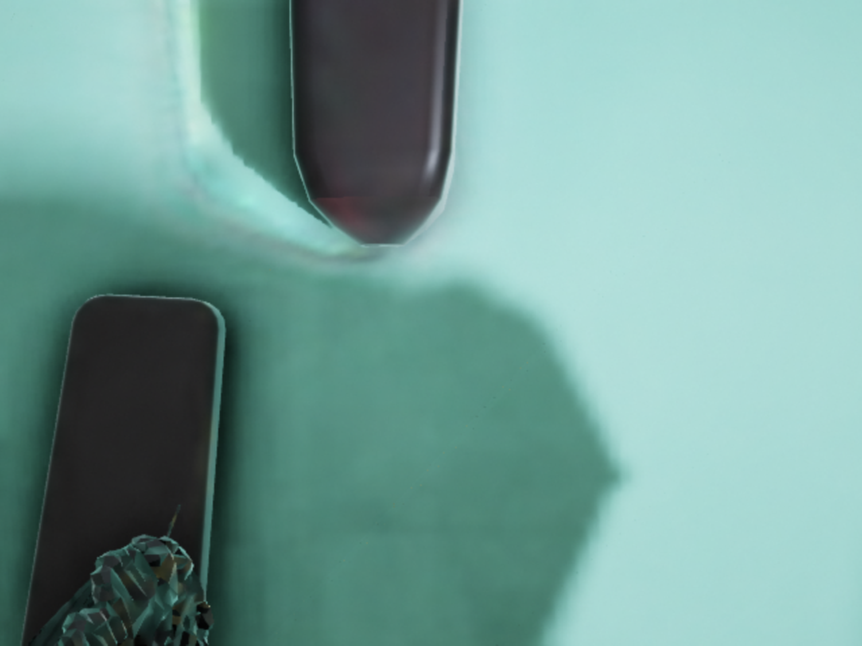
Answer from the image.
Give the lateral move that would center the gripper on the point at [80, 436]. Answer in cm. No need to be exact. Write numbers in words. four centimetres left
tool tip to the point at [218, 365], distance please
Answer in cm. No need to be exact. Write numbers in words. four centimetres
How far should the end effector advance along its axis to be level with the point at [424, 43] in cm? No need to be exact. Write numbers in words. four centimetres
What is the lateral distance, with direction, from the gripper tips to the point at [424, 43] in cm? No need to be exact. Write numbers in words. one centimetre left
